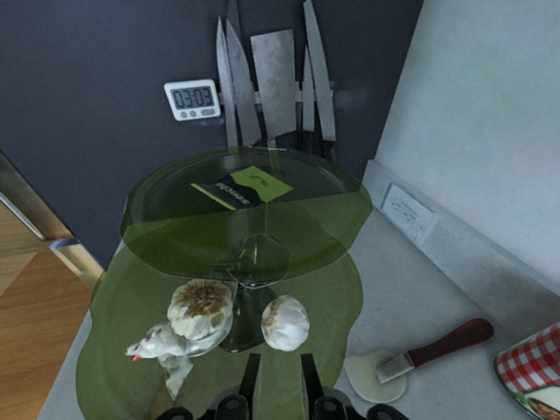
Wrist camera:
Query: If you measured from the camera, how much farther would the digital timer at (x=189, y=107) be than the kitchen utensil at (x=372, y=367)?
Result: 0.089 metres.
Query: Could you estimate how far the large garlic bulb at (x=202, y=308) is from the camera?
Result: 0.164 metres.
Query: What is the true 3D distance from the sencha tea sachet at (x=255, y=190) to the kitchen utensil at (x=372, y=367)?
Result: 0.285 metres.
